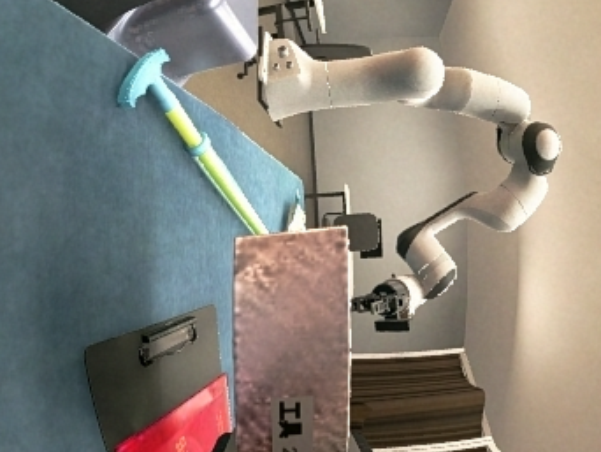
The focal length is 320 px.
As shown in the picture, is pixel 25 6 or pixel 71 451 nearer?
pixel 25 6

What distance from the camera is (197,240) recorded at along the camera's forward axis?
14.25 inches

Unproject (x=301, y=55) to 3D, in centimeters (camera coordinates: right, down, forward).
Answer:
(0.3, -38.1, 63.6)

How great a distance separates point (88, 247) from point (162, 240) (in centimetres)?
9.8

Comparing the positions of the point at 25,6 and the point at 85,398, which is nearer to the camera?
the point at 25,6

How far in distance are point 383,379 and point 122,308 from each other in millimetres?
1441

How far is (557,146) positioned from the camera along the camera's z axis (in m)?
0.51

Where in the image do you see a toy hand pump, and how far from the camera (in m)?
(202, 157), 0.339 m

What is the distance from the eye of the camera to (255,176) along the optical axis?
0.58 metres

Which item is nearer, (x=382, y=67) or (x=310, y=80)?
(x=382, y=67)

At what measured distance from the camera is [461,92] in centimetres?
58.5

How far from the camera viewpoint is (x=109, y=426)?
17.9 centimetres

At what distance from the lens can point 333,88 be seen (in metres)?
0.63

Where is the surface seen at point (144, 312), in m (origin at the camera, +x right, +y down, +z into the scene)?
(-0.140, 0.078, 0.255)

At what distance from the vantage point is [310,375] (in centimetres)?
10.9

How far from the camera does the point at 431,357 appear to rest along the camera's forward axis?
1425mm

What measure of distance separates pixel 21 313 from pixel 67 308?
0.04 meters

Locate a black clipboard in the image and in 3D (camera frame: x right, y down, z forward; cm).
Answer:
(139,389), at (-13.9, 14.3, 22.5)

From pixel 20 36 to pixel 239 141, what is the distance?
0.40 meters
